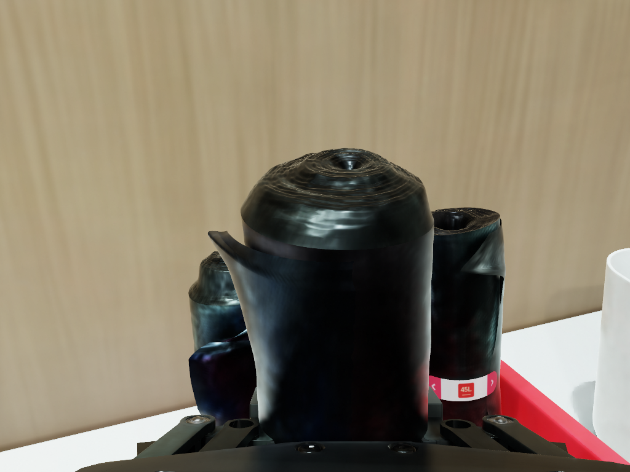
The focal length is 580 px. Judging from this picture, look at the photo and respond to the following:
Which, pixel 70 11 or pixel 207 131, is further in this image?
pixel 207 131

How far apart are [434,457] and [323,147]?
290 millimetres

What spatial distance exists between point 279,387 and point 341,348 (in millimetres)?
18

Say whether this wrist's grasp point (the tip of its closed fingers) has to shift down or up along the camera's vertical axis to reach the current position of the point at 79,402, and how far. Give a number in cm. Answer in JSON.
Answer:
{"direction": "down", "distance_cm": 5.8}

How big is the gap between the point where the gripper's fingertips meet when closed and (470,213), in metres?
0.149

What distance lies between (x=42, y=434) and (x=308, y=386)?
32.7 cm

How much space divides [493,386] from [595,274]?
11.51 inches

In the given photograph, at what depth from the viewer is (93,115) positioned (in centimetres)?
31.3

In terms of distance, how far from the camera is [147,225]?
34.5cm

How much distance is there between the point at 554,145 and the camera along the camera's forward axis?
0.438 meters

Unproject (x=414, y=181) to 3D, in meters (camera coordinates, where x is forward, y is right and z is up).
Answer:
(0.110, 0.019, 0.010)

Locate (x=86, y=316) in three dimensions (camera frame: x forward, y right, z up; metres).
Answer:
(0.351, -0.138, -0.049)

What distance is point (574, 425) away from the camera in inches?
10.72

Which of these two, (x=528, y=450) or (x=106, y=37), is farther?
(x=106, y=37)

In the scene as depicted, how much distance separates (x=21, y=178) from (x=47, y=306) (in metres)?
0.078

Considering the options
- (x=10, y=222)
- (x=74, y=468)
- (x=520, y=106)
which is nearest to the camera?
(x=10, y=222)

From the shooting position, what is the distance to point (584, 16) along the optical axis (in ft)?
1.336

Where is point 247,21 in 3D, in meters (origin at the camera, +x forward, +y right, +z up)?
(0.325, -0.038, 0.120)

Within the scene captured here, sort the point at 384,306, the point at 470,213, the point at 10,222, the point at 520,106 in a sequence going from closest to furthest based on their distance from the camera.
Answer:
the point at 384,306 → the point at 470,213 → the point at 10,222 → the point at 520,106

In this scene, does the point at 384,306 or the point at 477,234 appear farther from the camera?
the point at 477,234

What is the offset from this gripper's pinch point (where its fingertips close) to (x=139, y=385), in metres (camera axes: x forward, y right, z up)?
(0.230, -0.122, -0.050)

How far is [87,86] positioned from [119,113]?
0.021 meters

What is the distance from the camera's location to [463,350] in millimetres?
256

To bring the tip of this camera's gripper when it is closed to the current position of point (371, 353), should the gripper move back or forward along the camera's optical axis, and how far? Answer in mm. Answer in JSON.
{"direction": "back", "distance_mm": 48}

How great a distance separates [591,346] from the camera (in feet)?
1.532

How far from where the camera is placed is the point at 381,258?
9.7cm

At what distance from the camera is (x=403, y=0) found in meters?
0.354
